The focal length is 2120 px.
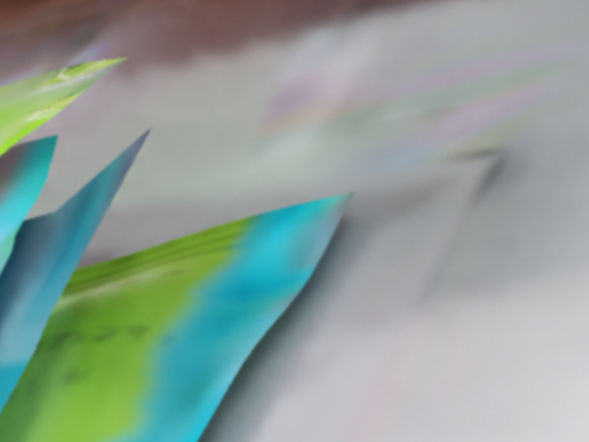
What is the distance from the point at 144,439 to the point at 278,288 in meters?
0.039

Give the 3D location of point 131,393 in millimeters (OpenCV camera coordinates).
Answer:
(-22, 24, 292)

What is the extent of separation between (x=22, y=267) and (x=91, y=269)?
0.139ft

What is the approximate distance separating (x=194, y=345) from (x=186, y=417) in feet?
0.051

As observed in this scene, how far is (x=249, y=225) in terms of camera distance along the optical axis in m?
0.330

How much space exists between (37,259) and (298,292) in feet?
0.129

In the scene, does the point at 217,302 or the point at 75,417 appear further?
the point at 217,302

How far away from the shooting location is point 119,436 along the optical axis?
0.286 metres

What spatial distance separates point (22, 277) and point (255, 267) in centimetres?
4.0

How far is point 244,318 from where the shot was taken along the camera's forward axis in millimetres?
306

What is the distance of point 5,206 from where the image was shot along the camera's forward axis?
286 mm

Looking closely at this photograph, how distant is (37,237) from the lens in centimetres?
30.3

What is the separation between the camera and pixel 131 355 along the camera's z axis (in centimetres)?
29.8

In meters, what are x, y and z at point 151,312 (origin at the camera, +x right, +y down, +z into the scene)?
(-0.021, 0.013, 0.306)

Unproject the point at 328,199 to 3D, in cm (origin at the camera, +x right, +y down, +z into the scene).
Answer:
(0.5, -0.3, 32.9)

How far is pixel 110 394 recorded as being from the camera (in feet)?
0.956

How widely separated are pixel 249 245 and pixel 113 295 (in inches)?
0.97

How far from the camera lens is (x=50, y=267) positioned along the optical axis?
28.9cm

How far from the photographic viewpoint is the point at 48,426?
28.9 cm
